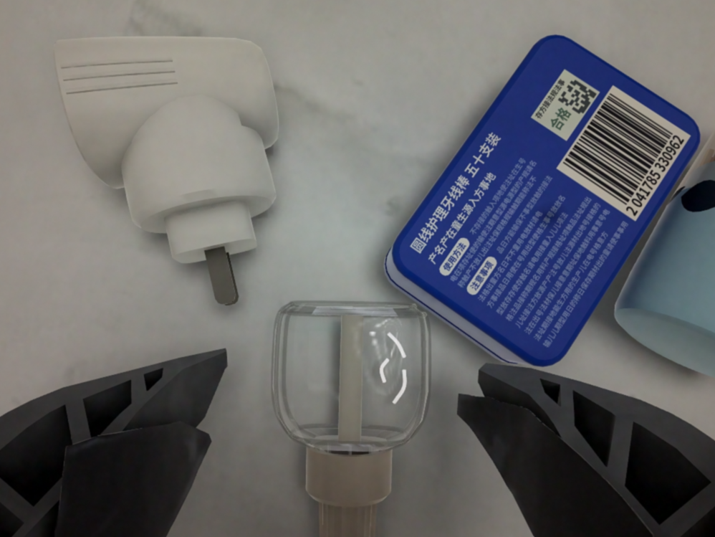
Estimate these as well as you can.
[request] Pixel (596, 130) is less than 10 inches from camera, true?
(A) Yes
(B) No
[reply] A
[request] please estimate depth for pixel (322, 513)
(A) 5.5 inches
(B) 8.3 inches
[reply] A
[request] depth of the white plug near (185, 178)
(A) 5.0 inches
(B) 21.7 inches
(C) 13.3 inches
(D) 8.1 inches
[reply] A
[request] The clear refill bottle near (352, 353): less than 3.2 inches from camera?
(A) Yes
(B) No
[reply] B
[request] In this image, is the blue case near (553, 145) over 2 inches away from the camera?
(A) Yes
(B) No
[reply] A
